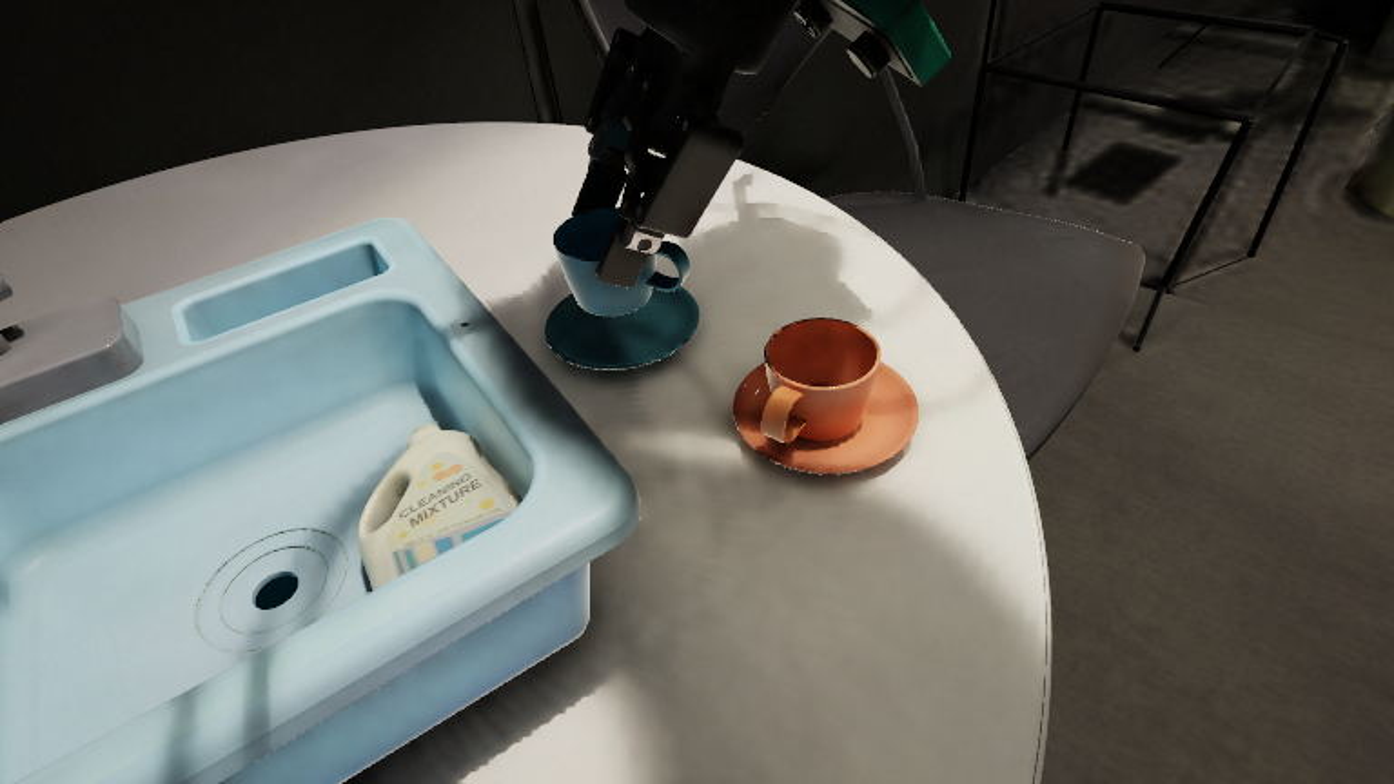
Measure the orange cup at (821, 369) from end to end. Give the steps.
True span: about 6.6 cm
Edges: (818, 440), (824, 317)
Span in the image = sqrt((824 - 818)^2 + (440 - 317)^2) = 123 px
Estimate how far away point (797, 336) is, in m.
0.411
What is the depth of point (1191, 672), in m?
1.382
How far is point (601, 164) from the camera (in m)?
0.434
